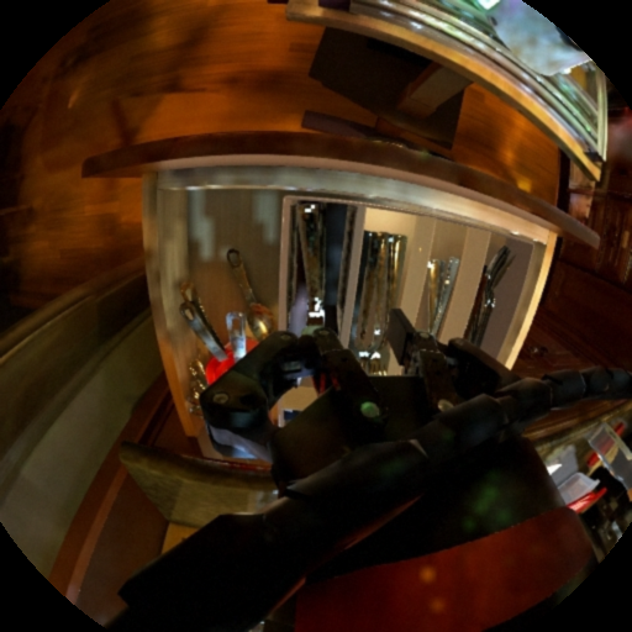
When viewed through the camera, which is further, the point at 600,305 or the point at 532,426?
the point at 600,305

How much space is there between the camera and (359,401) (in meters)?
0.076

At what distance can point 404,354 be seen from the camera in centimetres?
13.7

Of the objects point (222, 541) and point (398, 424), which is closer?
point (222, 541)

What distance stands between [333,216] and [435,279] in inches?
5.52

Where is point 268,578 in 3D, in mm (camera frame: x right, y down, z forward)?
(-4, 19, 12)

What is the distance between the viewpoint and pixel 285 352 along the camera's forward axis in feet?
0.370

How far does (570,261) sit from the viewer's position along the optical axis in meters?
0.843

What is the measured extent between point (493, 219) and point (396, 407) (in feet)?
0.729

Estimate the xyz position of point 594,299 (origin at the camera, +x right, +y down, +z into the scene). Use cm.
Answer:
(126.3, -7.6, 68.7)

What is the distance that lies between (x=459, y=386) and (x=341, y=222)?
0.597ft

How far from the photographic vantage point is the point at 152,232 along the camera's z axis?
196mm

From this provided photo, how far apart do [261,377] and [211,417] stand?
0.026 meters

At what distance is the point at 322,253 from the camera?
0.257 metres

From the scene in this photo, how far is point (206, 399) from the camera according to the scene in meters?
0.077

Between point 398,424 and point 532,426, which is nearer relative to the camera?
point 398,424

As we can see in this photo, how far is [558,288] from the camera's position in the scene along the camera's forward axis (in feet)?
3.041
